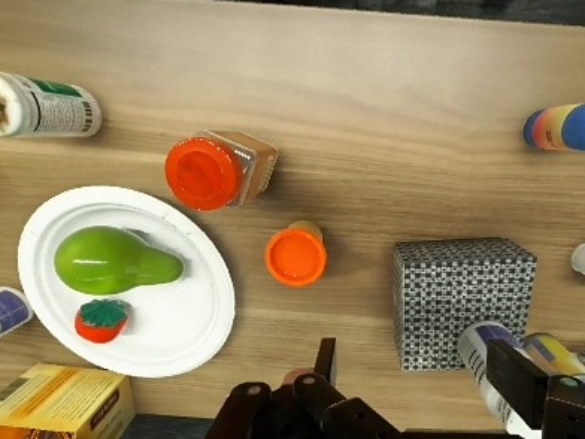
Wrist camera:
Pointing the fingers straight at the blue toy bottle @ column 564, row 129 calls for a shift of 12.3 cm right and 13.0 cm up.
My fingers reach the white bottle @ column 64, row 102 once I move 25.0 cm left, 15.6 cm up and 8.3 cm forward.
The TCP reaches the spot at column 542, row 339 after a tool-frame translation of 18.0 cm right, 6.6 cm down and 16.1 cm forward.
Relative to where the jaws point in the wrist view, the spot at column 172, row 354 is 9.0 cm down.
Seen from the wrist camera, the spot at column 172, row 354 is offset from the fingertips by 22.8 cm left.
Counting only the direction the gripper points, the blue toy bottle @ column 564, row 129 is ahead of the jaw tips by 7.1 cm.
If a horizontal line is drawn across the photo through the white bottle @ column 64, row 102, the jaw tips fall below it.
